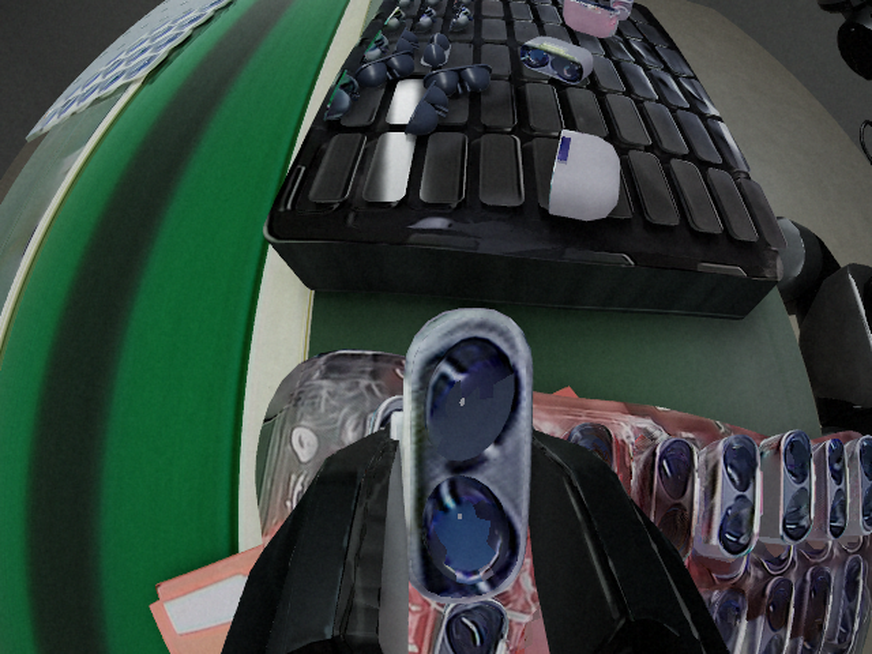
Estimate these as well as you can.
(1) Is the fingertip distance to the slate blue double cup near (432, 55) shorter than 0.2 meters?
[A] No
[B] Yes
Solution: [A] No
